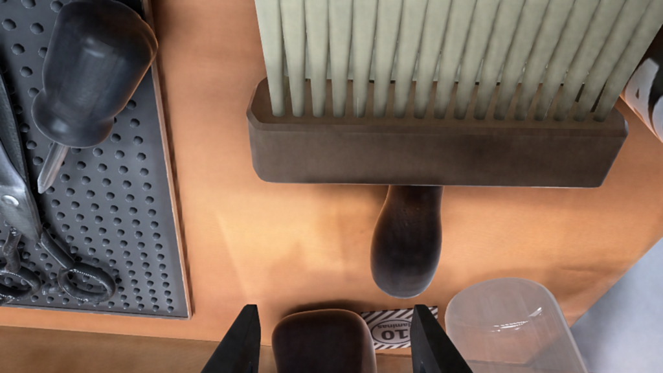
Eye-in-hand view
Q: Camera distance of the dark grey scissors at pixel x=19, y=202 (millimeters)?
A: I'd say 173 mm.
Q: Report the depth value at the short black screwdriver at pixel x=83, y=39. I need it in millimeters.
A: Somewhere near 109 mm.
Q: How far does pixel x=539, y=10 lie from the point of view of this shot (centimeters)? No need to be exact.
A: Roughly 10 cm.
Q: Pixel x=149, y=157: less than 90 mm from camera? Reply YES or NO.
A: NO
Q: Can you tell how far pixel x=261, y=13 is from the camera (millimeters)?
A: It's roughly 103 mm from the lens.
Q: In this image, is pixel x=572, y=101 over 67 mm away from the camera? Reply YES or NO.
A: YES
